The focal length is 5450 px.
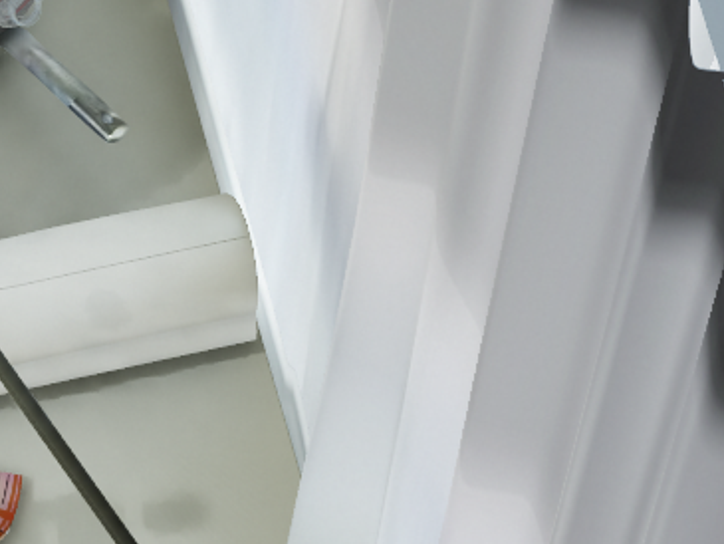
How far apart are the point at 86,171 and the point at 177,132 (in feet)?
0.285

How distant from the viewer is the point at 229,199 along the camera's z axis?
177.29 inches

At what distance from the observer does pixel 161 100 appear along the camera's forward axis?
4649mm

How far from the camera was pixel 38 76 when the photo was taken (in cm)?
455.6

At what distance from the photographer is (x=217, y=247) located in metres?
4.471

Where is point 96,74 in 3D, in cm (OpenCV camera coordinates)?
(-22.7, -16.9, 465.6)

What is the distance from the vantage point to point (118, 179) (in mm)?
4612

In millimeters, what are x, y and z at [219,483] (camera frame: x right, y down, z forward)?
(-118, 174, 4493)

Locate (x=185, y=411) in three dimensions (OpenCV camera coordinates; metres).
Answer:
(-0.146, 0.116, 4.520)

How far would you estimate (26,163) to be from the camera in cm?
461.3

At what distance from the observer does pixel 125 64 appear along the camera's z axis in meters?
4.662

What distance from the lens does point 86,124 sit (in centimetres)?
452.5

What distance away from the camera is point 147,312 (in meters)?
4.466
